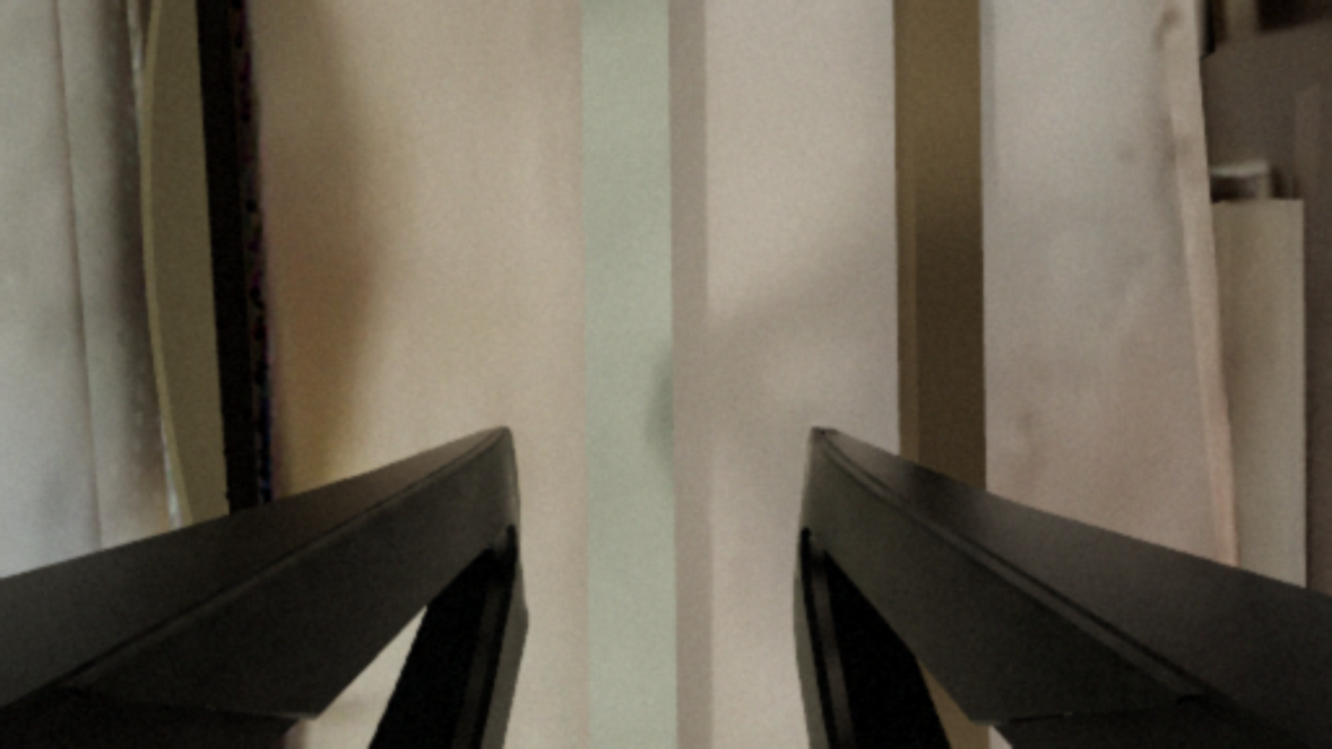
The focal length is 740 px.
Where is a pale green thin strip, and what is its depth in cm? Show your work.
Position in the image: (630, 113)
Edge pixels: (585, 374), (673, 373)
Span in the image = sqrt((673 - 585)^2 + (374 - 373)^2) = 88 px
True span: about 1.4 cm
Depth = focal length * true span / span in the image = 740 * 1.4 / 88 = 11.8 cm
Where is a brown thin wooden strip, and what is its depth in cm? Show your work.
Position in the image: (950, 381)
Edge pixels: (897, 246), (982, 245)
Span in the image = sqrt((982 - 897)^2 + (246 - 245)^2) = 85 px
True span: about 1.3 cm
Depth = focal length * true span / span in the image = 740 * 1.3 / 85 = 11.3 cm
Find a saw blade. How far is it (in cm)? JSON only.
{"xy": [188, 123], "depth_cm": 11.6}
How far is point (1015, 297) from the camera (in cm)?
13.0
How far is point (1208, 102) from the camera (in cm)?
24.2
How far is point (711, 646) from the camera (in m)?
0.129
